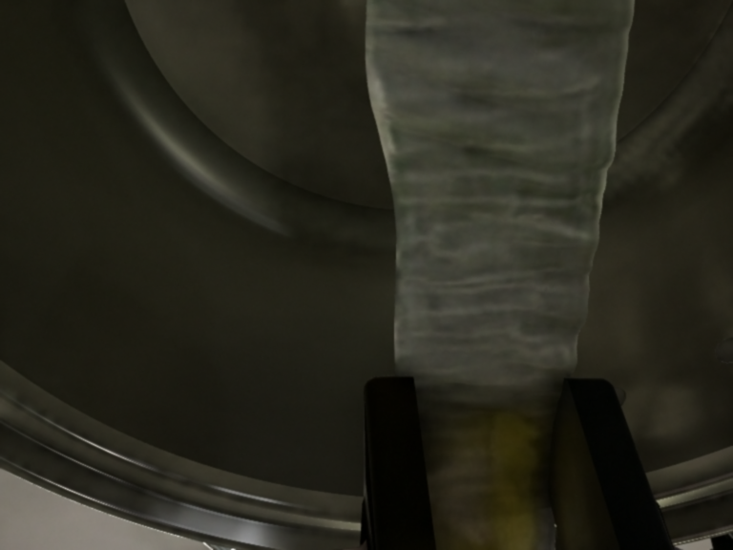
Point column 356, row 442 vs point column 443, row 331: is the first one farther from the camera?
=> yes
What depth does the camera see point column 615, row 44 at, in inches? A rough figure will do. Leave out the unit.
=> 3
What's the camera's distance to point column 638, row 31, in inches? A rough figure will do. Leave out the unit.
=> 6
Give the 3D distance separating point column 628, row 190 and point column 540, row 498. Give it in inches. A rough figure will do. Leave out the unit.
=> 4
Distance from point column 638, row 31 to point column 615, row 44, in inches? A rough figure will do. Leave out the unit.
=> 4
